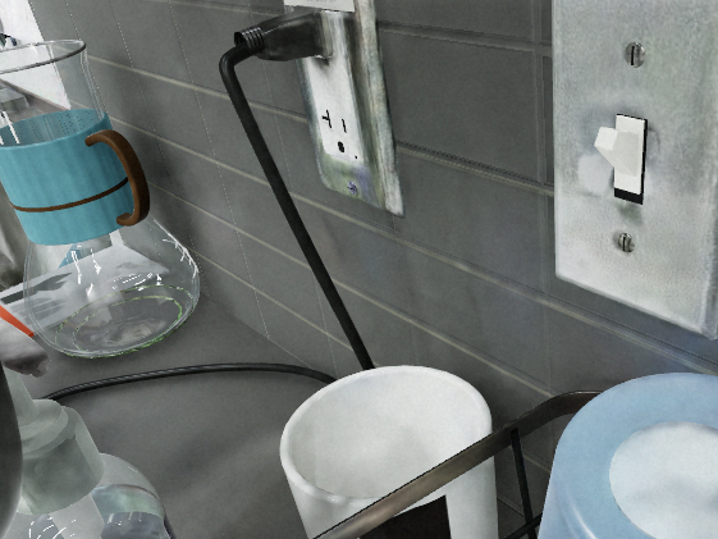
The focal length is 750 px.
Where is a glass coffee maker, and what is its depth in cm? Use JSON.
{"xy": [110, 284], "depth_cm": 54.3}
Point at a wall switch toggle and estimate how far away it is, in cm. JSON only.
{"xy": [609, 138], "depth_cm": 22.1}
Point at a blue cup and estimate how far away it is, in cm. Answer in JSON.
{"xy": [716, 484], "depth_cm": 17.3}
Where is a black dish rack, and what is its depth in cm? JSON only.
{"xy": [525, 421], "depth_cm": 27.5}
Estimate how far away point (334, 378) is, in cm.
51.2
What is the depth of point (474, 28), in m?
0.265
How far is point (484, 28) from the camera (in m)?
0.262
